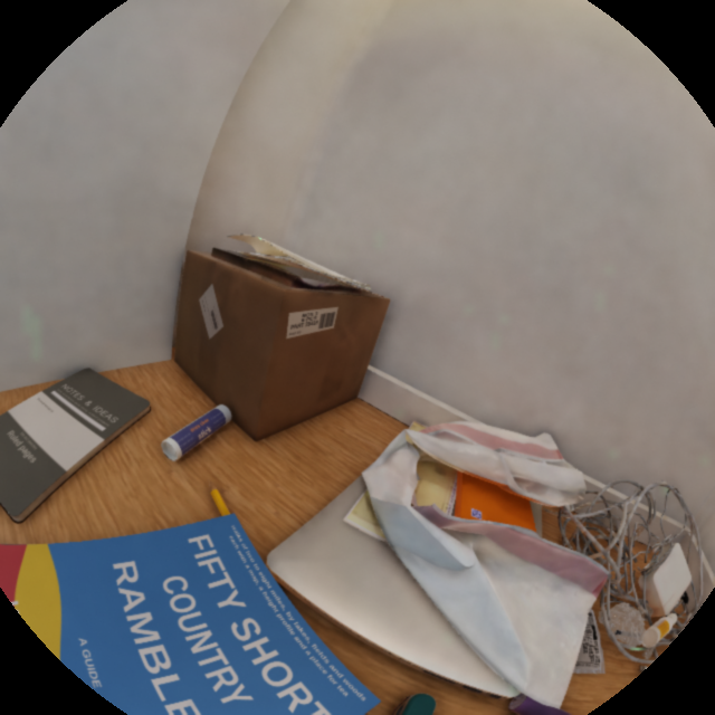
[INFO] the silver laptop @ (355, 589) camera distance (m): 0.16
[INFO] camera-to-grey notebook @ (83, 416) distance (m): 0.20
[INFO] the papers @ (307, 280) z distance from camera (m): 0.27
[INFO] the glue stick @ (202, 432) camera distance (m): 0.26
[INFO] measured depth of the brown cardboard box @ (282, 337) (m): 0.26
